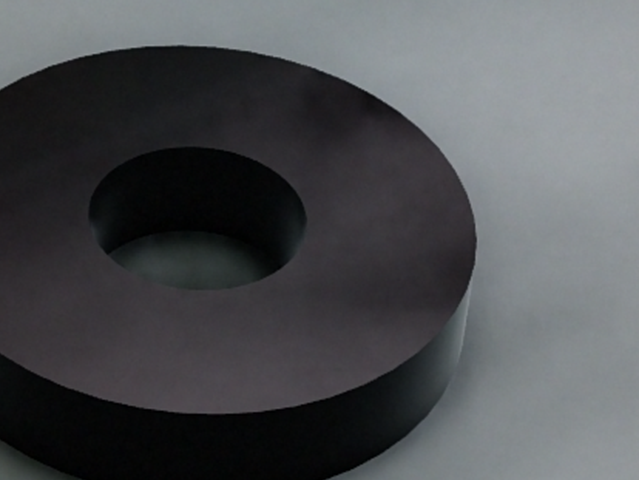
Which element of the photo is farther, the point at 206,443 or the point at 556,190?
the point at 556,190

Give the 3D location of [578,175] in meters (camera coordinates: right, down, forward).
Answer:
(0.041, -0.010, 0.467)

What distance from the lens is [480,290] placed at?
1.459 feet

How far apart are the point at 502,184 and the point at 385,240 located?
0.044 meters

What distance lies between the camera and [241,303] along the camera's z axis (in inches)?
16.26

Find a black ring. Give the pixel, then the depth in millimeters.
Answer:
[346, 167], 437 millimeters

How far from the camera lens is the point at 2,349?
40.2 cm

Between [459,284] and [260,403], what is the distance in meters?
0.038

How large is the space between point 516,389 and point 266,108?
0.058 meters

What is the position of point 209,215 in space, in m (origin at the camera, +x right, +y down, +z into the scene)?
(-0.017, -0.004, 0.447)

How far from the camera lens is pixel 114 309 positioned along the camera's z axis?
410mm

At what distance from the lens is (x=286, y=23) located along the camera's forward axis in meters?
0.490

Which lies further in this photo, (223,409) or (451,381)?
(451,381)

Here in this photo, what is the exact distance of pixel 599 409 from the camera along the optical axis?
42.7cm

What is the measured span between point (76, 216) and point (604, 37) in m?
0.113

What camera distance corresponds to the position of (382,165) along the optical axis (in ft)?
1.437

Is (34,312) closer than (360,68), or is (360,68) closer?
(34,312)

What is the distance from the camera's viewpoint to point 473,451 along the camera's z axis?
419mm
